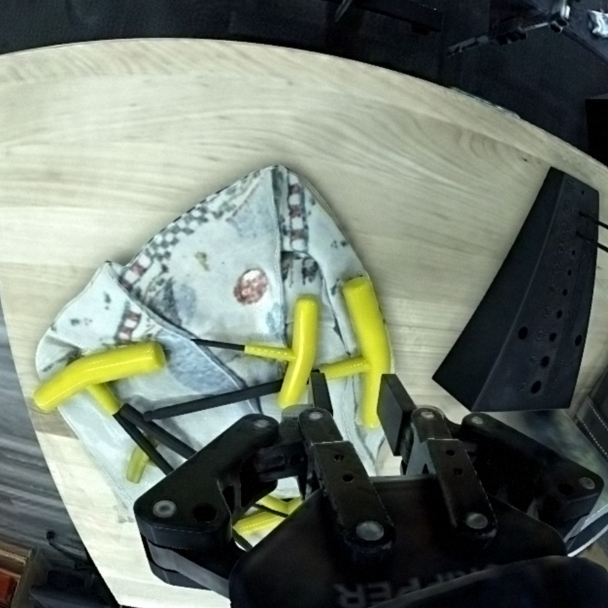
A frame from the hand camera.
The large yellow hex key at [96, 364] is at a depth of 220 millimetres.
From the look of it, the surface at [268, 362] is 257 millimetres from the camera.
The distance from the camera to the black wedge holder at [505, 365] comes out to 245 millimetres.
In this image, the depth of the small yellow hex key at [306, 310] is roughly 227 millimetres.
